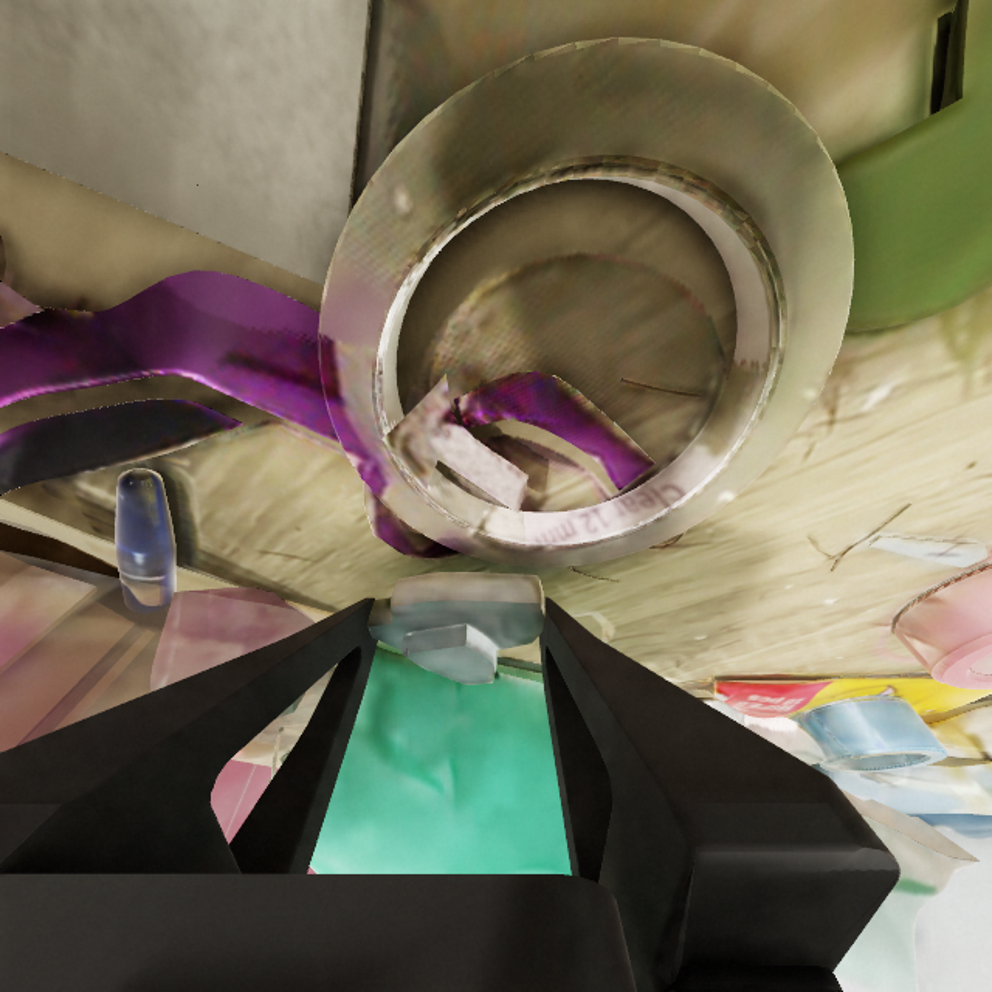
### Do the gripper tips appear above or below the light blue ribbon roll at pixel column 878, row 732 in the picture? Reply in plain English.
In the picture, the gripper tips are above the light blue ribbon roll at pixel column 878, row 732.

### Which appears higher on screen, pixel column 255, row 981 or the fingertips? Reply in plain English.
The fingertips are higher in the picture.

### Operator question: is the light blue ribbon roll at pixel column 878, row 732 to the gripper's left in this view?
no

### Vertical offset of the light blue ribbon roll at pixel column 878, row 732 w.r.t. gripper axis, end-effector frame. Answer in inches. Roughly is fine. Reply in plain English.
Jog 4 in down.

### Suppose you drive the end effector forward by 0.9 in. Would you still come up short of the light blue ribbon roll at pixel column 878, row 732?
yes

